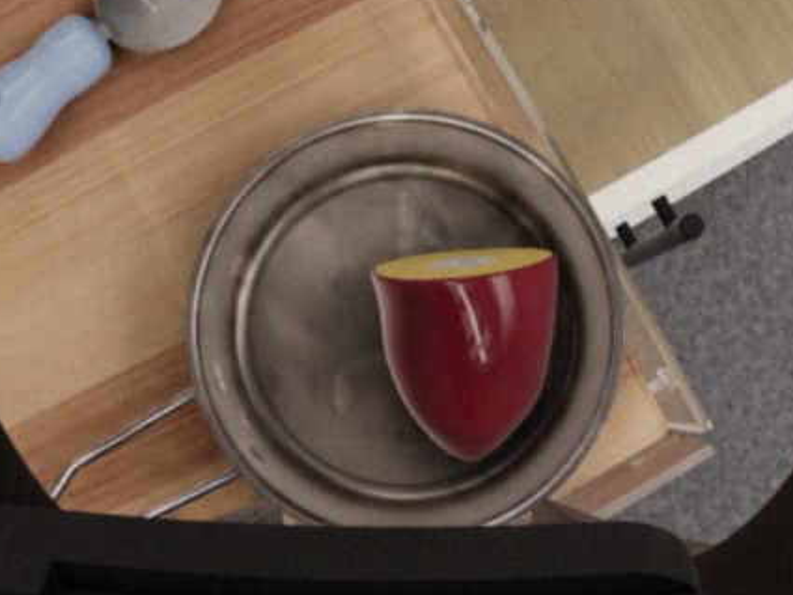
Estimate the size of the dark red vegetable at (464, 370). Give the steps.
Actual size ≈ 4.9 cm
Endpoints: (464, 250), (464, 460)
Size in the image = 460 − 250 = 210 px
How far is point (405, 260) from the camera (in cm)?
21.4
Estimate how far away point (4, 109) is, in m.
0.217
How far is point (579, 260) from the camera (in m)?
0.213
